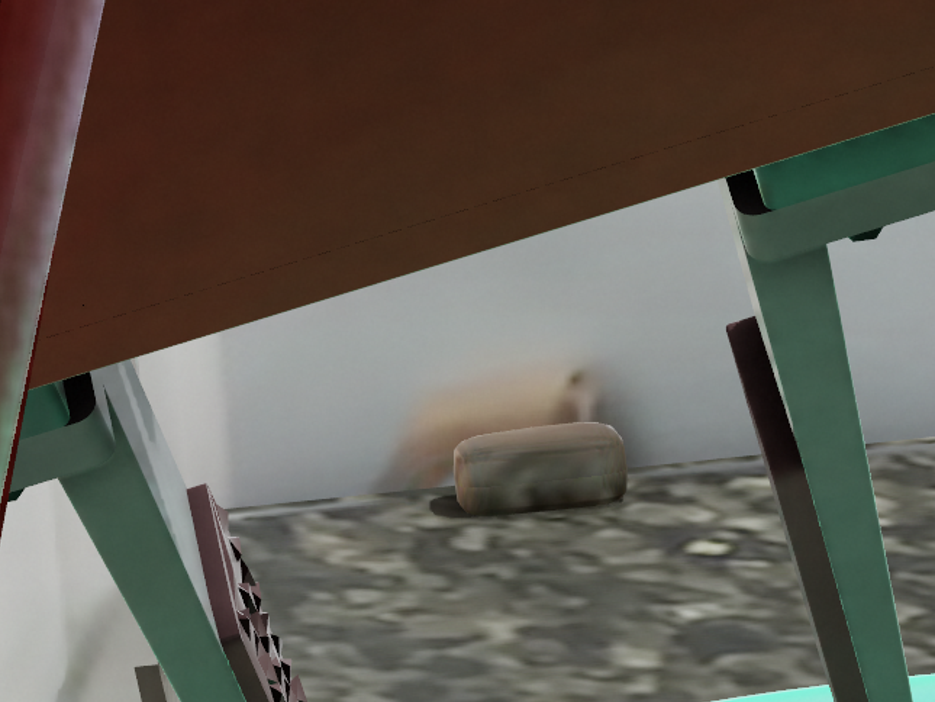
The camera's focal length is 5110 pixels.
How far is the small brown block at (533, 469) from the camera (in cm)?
106.3
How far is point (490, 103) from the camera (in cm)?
40.4
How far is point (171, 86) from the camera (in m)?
0.40
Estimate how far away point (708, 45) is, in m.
0.41
